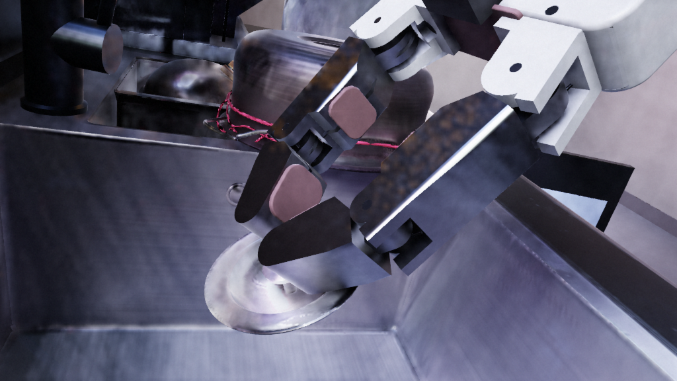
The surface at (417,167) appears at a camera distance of 19.3 cm.
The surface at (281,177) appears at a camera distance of 25.0 cm.
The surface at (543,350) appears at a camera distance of 33.8 cm.
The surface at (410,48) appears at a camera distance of 27.7 cm.
